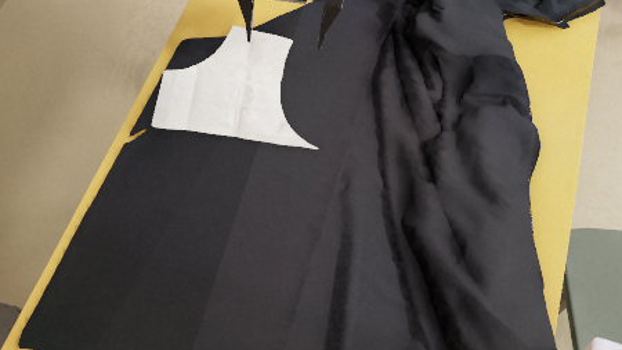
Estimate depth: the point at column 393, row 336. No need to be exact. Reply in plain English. The point at column 393, row 336 is at a depth of 1.2 m.
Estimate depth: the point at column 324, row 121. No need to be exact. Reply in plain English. The point at column 324, row 121 is at a depth of 1.3 m.
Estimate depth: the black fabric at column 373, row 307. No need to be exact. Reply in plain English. The black fabric at column 373, row 307 is at a depth of 1.2 m.
